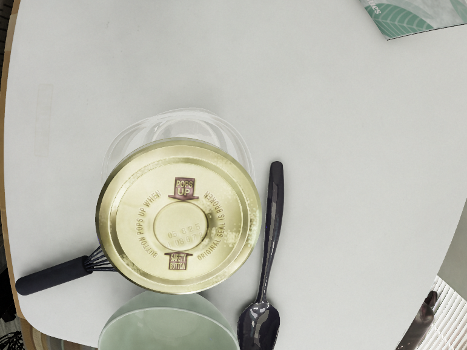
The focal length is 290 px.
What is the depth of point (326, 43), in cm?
24.6
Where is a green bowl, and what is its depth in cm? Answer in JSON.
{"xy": [134, 343], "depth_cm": 32.8}
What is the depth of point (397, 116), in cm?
26.7
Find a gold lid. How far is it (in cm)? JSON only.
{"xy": [185, 236], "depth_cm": 11.5}
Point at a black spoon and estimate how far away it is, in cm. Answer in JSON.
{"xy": [252, 323], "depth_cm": 34.1}
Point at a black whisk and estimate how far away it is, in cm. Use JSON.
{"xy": [57, 278], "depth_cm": 29.3}
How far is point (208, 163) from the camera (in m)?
0.106
